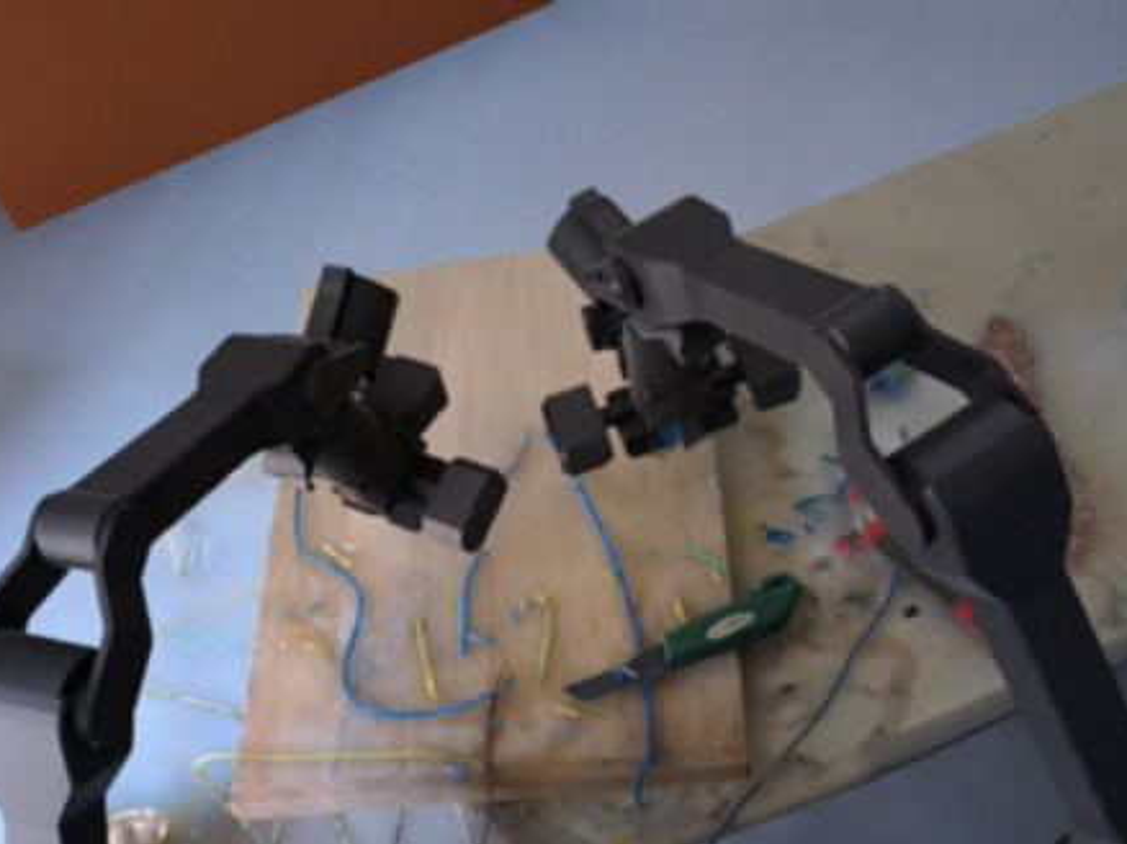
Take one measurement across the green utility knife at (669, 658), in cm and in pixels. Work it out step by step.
Real span: about 18.8 cm
Edge pixels: (586, 702), (802, 589)
Span in pixels = sqrt((802 - 586)^2 + (702 - 589)^2) = 244 px
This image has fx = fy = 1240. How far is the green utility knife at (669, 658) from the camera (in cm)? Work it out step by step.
Distance = focal length * real span / span in pixels = 1240 * 18.8 / 244 = 95.5 cm
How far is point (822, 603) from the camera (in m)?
0.976
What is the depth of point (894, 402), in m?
1.081
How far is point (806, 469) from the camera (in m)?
1.056
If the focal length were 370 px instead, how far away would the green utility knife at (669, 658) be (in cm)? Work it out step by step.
Distance = focal length * real span / span in pixels = 370 * 18.8 / 244 = 28.5 cm
